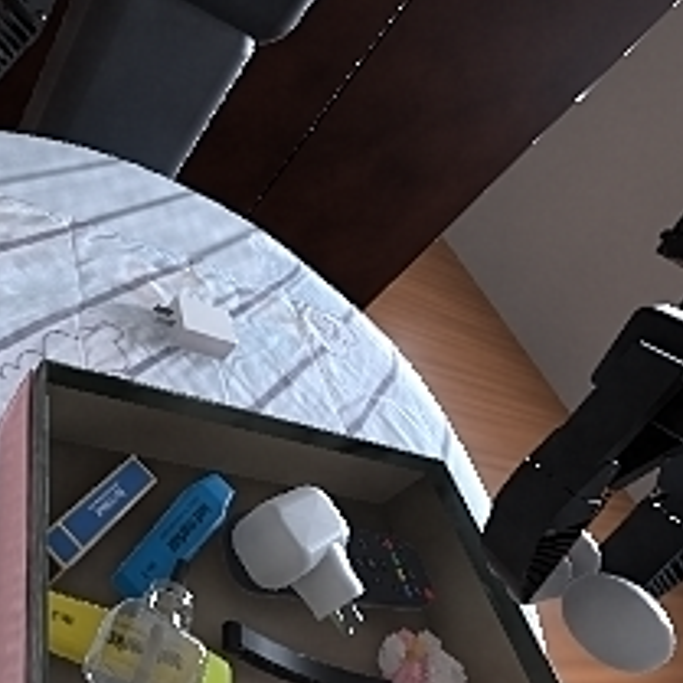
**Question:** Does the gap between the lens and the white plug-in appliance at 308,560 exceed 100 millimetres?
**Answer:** yes

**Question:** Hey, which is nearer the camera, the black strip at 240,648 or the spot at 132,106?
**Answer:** the black strip at 240,648

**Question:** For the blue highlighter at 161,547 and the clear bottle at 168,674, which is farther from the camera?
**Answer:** the blue highlighter

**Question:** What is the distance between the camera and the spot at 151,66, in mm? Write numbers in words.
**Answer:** six hundred thirteen millimetres

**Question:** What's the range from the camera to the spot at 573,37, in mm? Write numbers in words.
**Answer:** one thousand seven hundred twenty-five millimetres

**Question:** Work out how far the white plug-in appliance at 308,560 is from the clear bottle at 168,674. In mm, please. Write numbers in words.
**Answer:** ninety-five millimetres

